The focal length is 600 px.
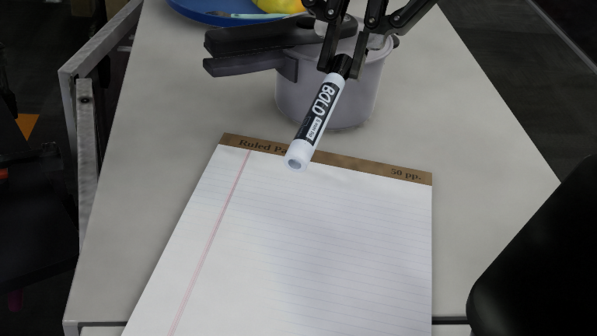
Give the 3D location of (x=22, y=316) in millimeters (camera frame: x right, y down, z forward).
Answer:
(-767, 413, 1674)

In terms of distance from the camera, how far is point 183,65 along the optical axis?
29.24 inches

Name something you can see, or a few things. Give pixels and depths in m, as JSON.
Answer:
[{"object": "marker", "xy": [331, 87], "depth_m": 0.451}]

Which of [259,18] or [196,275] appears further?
[259,18]

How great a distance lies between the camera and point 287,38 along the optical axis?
0.602 metres

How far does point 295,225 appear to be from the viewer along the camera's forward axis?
20.66 inches

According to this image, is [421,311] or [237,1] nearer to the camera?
[421,311]

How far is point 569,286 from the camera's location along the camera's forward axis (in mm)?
279

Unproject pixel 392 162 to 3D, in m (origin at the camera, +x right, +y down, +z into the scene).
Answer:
(0.097, -0.006, 0.625)

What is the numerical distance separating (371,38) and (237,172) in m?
0.190

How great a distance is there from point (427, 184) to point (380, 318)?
0.179 meters

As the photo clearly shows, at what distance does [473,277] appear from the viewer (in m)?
0.506

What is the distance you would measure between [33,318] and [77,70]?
3.561ft

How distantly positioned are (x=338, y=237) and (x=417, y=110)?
25.7cm

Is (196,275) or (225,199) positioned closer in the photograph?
(196,275)

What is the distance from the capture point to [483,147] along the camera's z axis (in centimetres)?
66.4

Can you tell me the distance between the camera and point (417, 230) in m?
0.536

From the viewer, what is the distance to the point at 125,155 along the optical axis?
59.1 centimetres
